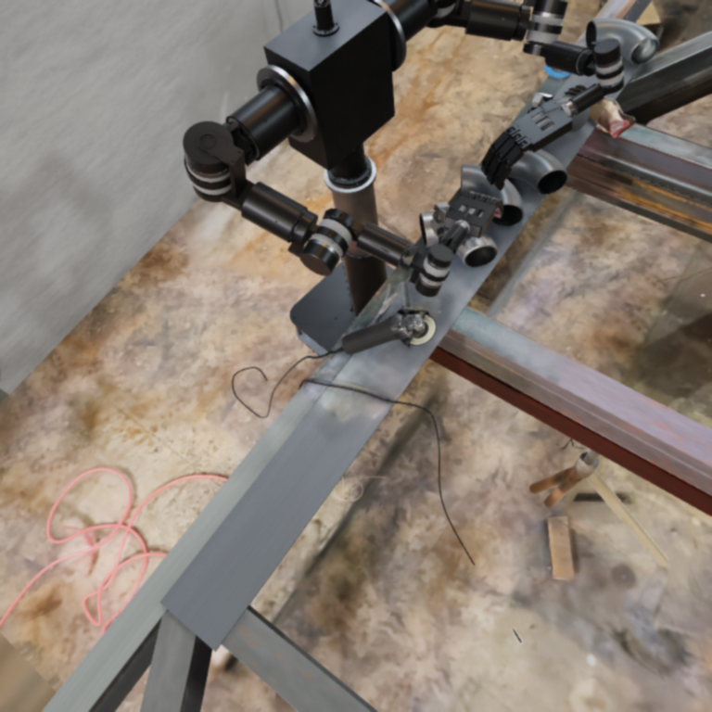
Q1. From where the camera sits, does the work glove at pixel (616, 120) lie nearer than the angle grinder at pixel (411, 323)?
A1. nope

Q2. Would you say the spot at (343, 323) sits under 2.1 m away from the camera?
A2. nope

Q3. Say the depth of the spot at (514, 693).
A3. 2.43 m

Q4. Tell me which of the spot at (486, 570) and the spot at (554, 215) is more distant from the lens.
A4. the spot at (554, 215)

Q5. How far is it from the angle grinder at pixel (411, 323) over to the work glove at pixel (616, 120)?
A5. 1.12 m

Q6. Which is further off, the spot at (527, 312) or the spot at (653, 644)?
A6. the spot at (527, 312)

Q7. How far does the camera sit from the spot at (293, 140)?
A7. 1.85 m

